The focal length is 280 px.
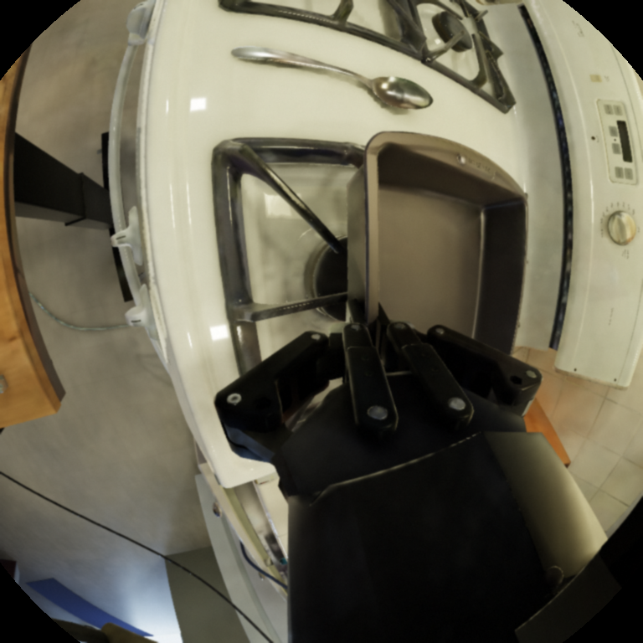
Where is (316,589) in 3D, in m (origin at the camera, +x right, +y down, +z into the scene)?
(-0.001, 0.047, 0.032)

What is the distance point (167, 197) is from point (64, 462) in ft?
5.251

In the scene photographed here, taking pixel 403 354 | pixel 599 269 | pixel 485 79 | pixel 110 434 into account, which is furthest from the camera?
pixel 110 434

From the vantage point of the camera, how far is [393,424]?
70mm

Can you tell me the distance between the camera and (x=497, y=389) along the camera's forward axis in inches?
3.59

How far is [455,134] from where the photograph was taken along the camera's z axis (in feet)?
0.860

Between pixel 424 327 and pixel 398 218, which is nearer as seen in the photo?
pixel 398 218

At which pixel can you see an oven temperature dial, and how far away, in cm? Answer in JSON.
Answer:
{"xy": [620, 231], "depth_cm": 21.8}

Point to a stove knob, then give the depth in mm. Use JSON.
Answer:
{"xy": [131, 236], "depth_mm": 180}

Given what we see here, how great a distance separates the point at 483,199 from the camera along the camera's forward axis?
21.9cm

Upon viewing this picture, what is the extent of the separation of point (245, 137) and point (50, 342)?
122.4cm

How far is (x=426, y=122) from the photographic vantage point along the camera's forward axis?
238 mm

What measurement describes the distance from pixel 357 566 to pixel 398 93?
326 mm

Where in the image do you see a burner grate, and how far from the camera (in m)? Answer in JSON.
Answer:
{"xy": [241, 323], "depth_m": 0.200}

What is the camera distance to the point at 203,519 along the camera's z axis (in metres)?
1.305

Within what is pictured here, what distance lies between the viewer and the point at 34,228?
0.607 metres

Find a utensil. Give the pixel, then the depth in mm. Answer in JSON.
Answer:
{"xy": [386, 87], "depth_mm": 201}

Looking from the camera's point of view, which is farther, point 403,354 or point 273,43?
point 273,43

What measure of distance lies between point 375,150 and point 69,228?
1.163 metres

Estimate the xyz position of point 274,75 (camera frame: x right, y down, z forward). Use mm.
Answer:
(-38, -199, 160)

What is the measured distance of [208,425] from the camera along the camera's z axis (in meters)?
0.203
